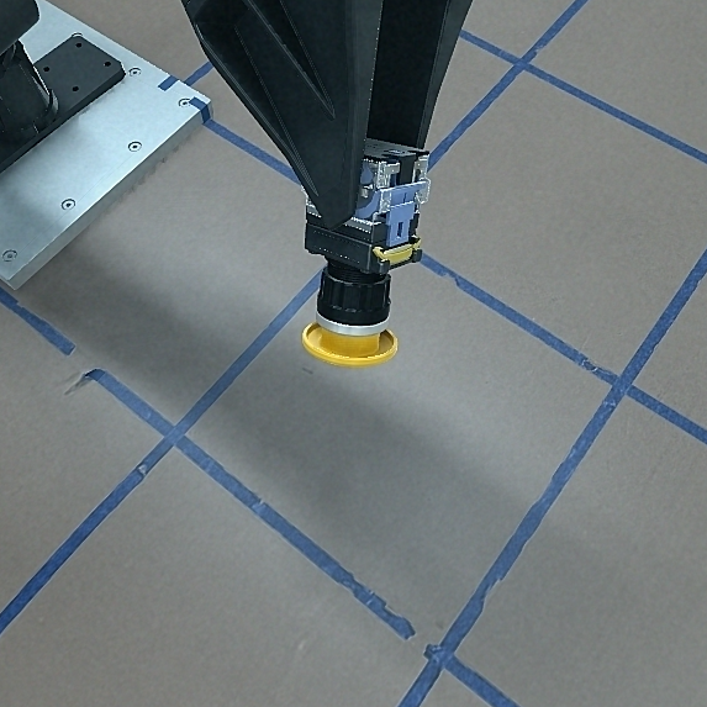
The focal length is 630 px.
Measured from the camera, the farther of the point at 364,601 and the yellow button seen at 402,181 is the point at 364,601.
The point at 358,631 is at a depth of 40.3 cm.
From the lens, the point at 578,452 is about 45.9 cm away.
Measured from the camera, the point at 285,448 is 45.5 cm away.
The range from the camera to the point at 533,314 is 50.8 cm.
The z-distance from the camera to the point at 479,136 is 58.8 cm.
